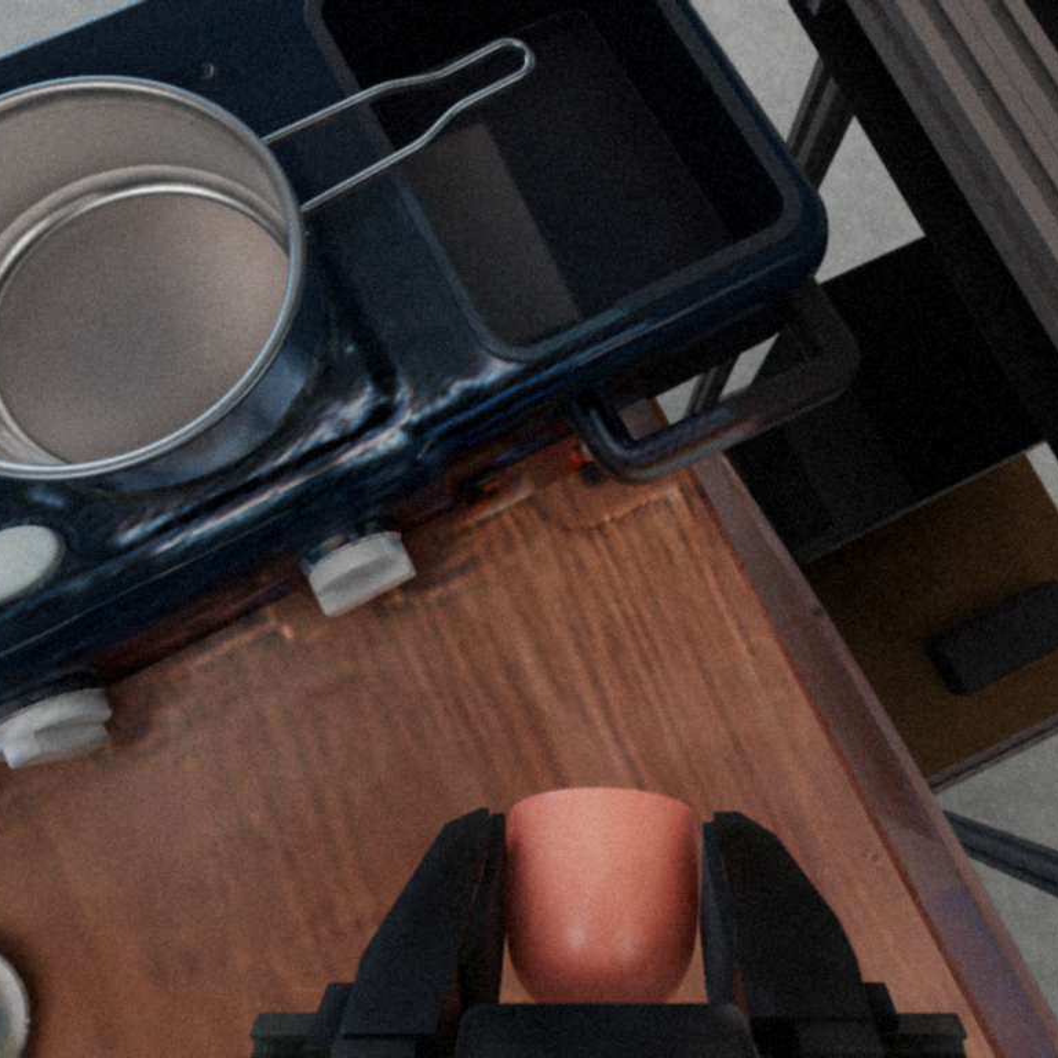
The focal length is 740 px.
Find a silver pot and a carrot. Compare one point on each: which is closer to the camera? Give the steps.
Silver pot: pixel (101, 218), depth ≈ 19.7 cm
Carrot: pixel (613, 942), depth ≈ 12.4 cm
Compare the depths: 12.4 < 19.7
Closer to the camera: carrot
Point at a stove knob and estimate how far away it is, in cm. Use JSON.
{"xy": [66, 723], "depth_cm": 20.0}
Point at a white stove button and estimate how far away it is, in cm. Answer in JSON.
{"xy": [14, 576], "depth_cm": 18.6}
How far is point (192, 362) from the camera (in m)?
0.190
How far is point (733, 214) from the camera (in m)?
0.242
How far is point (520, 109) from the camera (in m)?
0.260
